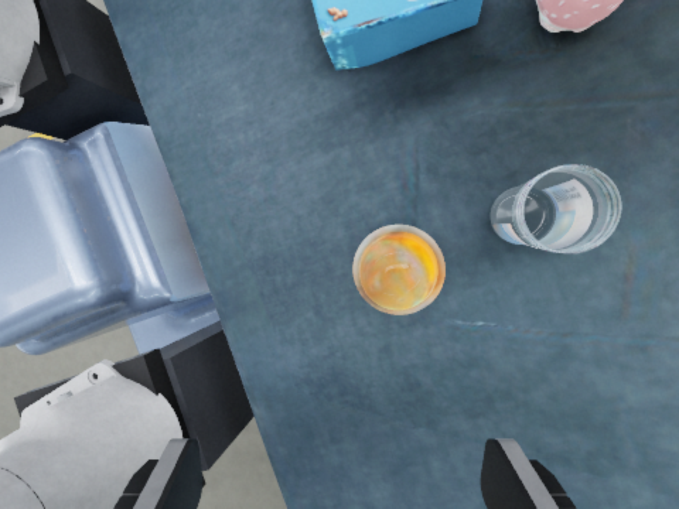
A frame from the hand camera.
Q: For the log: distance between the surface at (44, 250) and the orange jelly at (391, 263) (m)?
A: 0.399 meters
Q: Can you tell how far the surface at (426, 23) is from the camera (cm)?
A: 32.1 centimeters
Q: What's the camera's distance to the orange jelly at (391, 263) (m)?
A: 0.319 meters
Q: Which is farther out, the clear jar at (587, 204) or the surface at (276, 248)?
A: the surface at (276, 248)
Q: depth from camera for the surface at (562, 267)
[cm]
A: 34.3 centimeters
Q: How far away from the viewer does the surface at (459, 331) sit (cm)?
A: 36.4 centimeters
